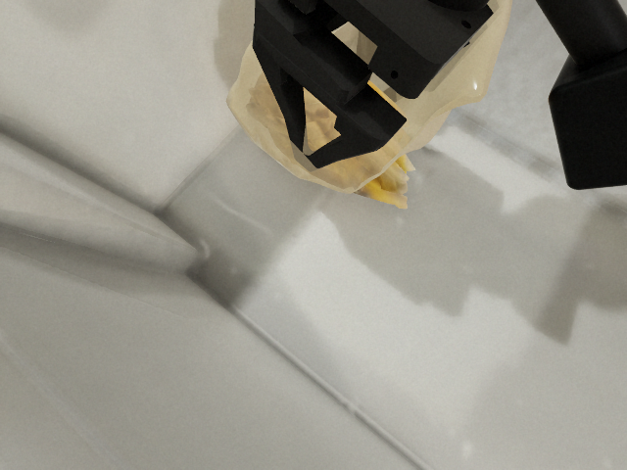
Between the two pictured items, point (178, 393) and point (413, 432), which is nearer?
point (178, 393)

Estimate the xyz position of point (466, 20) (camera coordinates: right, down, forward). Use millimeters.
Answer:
(52, -73, 93)

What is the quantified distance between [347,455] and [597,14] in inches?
6.93

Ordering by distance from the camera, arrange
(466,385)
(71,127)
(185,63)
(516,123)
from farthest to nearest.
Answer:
(516,123) → (466,385) → (185,63) → (71,127)

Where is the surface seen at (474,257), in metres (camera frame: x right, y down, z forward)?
(0.118, 0.016, 0.201)

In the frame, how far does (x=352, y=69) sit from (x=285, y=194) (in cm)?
12.0

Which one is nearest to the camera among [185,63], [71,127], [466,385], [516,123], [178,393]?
[178,393]

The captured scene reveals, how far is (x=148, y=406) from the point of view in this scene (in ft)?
0.209

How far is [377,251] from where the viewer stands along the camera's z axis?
20.1 cm

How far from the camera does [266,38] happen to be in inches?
4.01

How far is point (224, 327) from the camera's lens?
0.152m

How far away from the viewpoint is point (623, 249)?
7.99 inches

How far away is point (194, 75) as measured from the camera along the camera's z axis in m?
0.167

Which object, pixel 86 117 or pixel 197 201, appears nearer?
pixel 86 117

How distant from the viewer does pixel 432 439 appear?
0.556ft

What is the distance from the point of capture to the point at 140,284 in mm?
123

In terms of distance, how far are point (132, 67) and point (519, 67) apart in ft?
0.749

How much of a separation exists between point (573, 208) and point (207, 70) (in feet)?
0.926

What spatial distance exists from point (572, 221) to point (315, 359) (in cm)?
21.8

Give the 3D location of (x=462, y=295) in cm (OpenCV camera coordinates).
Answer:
(10.5, 4.2, 19.3)

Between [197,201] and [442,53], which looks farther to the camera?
[197,201]

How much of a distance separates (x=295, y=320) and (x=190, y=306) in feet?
0.235

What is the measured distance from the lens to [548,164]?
8.49 inches
